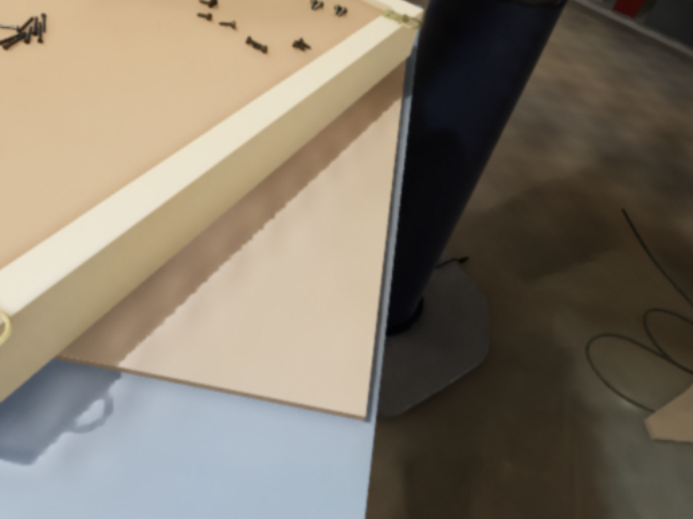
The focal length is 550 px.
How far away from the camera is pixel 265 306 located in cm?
27.5

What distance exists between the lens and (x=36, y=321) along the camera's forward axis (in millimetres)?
216

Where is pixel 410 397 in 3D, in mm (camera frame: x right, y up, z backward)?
(130, -277, -1131)

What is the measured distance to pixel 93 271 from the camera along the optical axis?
0.230m

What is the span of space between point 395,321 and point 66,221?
99.9 centimetres

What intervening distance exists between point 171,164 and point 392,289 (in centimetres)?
86.5

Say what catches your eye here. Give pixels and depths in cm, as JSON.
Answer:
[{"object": "shallow wooden tray", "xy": [38, 262], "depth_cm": 21.8}, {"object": "tan sheet", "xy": [231, 299], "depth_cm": 27.4}]

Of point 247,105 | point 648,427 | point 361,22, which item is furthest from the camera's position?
point 648,427

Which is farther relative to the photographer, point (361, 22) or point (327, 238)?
point (361, 22)

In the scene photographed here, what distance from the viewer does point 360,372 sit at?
262 millimetres

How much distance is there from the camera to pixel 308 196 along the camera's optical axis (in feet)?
1.080

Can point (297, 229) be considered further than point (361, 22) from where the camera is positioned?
No

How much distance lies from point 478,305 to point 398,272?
0.342m

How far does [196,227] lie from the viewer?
288mm

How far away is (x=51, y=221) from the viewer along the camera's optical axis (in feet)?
0.784

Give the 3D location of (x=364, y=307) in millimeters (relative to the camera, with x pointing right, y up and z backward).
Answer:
(10, -25, -286)

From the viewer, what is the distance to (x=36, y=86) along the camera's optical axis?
292mm

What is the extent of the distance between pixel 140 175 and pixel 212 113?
62mm
